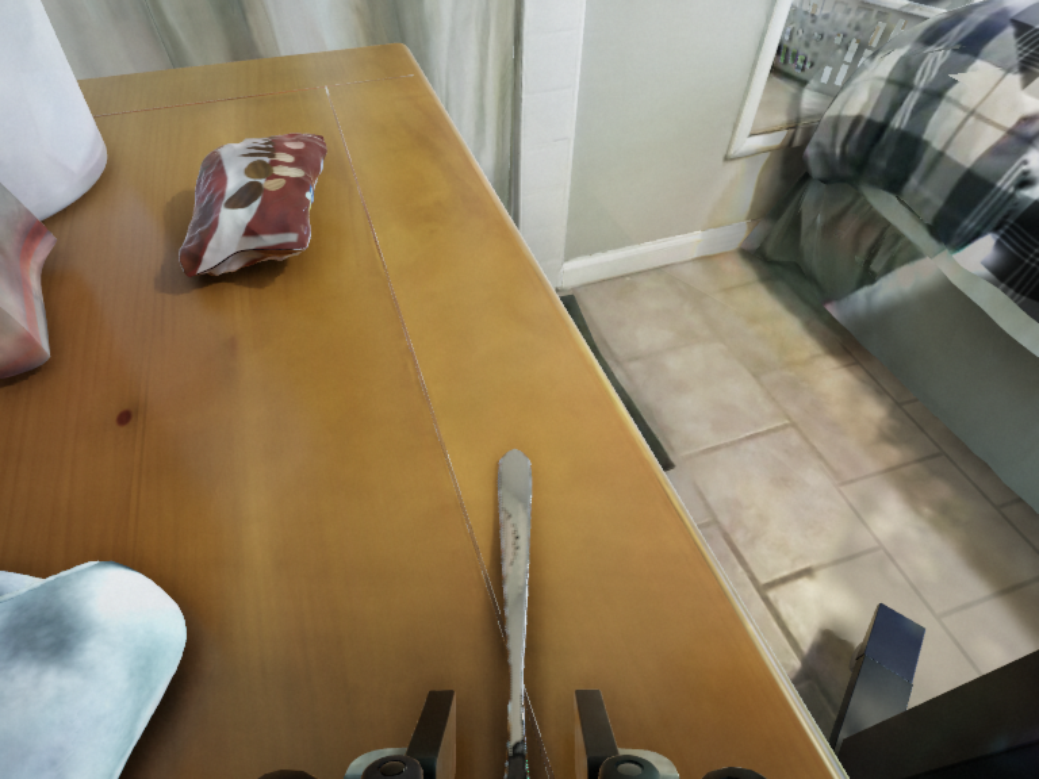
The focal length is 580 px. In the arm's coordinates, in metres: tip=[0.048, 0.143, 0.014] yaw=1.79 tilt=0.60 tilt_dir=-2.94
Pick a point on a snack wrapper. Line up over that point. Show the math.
Snack wrapper: at (240, 206)
Spot straight below the gripper: (514, 738)
Error right in the picture ≈ -0.144 m
Error up in the picture ≈ 0.236 m
Picture right, in the arm's axes = (cos(yaw), sin(yaw)) = (cos(1.79), sin(1.79)) = (-0.217, 0.976)
Picture up, in the arm's axes = (-sin(yaw), cos(yaw)) = (-0.976, -0.217)
Move = error right × picture right + error up × picture up = -0.144 × (-0.217, 0.976) + 0.236 × (-0.976, -0.217) = (-0.199, -0.192) m
Target = tip + move = (0.048, 0.143) + (-0.199, -0.192) = (-0.151, -0.049) m
Length of the move = √((-0.199)² + (-0.192)²) = 0.277 m
Lined up already (within 0.02 m)? 0.277 ≥ 0.02, so no
